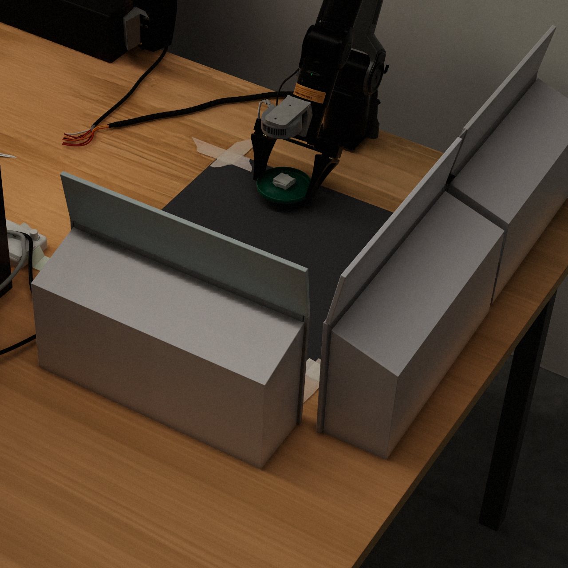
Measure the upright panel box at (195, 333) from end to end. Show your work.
Actual size ≈ 36.7 cm
Endpoints: (39, 271), (305, 377)
Size in the image = √((305 − 39)² + (377 − 271)²) = 286 px
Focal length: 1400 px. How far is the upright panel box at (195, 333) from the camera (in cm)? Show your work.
Distance = focal length × actual size ÷ size in the image = 1400 × 36.7 ÷ 286 = 179.7 cm
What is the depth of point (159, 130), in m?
2.330
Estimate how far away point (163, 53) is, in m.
2.504
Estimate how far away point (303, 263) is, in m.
2.080
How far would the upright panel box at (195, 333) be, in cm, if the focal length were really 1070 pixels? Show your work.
Distance = focal length × actual size ÷ size in the image = 1070 × 36.7 ÷ 286 = 137.3 cm
